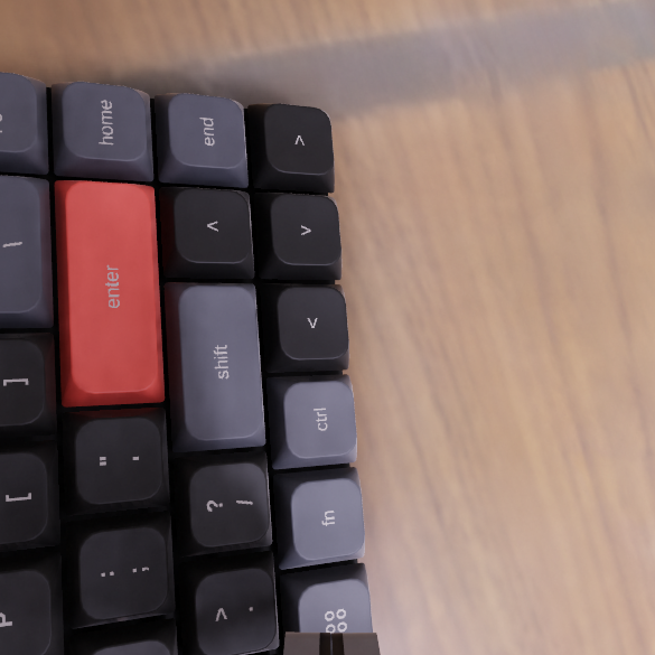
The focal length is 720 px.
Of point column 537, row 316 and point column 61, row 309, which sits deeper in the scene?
point column 537, row 316
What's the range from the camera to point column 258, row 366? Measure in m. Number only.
0.138
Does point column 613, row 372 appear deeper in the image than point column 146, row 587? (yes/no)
Yes.
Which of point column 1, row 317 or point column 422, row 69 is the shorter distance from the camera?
point column 1, row 317
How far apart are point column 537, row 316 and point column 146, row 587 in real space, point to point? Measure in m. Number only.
0.117
